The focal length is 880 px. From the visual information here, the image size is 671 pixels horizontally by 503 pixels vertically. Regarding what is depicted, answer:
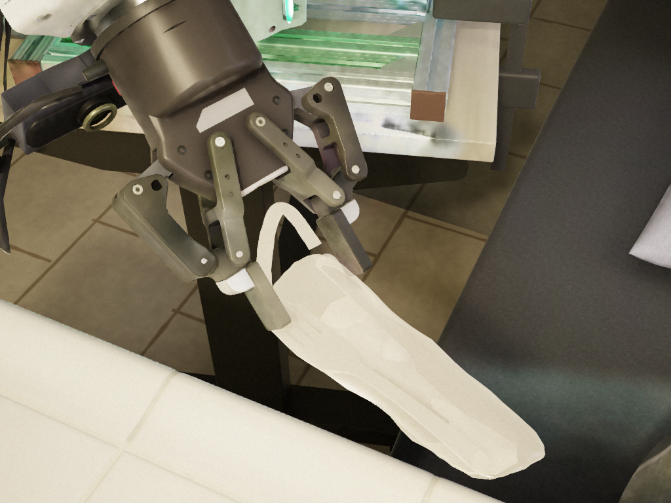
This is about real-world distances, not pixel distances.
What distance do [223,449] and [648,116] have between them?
3.953 feet

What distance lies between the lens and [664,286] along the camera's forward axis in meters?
1.20

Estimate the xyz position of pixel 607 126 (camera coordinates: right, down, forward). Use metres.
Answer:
(0.446, -0.206, 1.440)

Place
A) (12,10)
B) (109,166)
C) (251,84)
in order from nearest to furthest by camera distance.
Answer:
1. (12,10)
2. (251,84)
3. (109,166)

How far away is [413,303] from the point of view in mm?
1755

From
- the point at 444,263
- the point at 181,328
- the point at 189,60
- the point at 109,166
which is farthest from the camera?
the point at 444,263

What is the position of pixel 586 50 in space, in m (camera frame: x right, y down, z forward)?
(0.455, -0.365, 1.594)

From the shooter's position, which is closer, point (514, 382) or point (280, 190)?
point (514, 382)

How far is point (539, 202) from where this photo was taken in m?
1.31

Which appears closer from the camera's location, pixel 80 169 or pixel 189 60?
pixel 189 60

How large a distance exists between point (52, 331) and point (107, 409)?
0.06 meters

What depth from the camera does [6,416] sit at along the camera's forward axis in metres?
0.47

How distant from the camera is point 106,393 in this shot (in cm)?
47.6

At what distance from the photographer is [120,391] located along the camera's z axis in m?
0.47

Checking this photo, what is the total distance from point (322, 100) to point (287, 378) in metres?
0.97

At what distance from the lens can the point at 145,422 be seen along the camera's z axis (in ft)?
1.52

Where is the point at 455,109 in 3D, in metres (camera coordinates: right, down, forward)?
(0.137, -0.162, 0.999)

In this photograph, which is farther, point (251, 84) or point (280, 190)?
point (280, 190)

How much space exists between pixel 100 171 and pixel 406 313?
82.1 centimetres

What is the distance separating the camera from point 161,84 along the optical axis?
0.42 meters

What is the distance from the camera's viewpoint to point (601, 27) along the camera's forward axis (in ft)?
5.39

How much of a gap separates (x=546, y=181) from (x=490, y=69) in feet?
1.13

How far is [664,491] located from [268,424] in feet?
1.64
